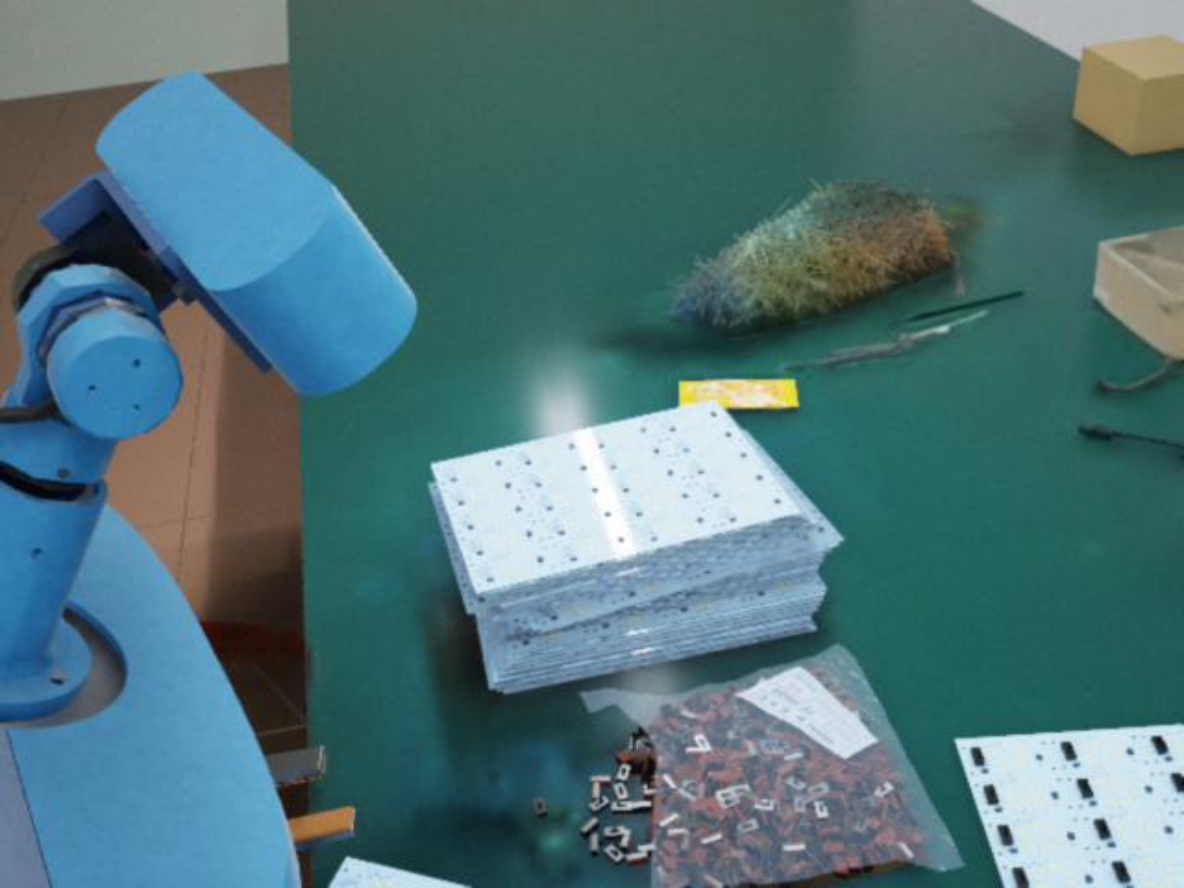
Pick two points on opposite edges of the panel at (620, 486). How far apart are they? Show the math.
True size: about 23.9 cm
Edge pixels: (453, 529), (756, 453)
Apparent size = sqrt((756 - 453)^2 + (529 - 453)^2) = 312 px
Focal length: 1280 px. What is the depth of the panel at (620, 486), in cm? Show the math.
Depth = focal length * true size / apparent size = 1280 * 23.9 / 312 = 98.1 cm
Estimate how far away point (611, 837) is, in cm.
81.2
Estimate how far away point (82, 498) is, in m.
0.391
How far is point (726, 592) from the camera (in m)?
0.948
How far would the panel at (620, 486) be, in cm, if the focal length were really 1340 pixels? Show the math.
Depth = focal length * true size / apparent size = 1340 * 23.9 / 312 = 102.6 cm
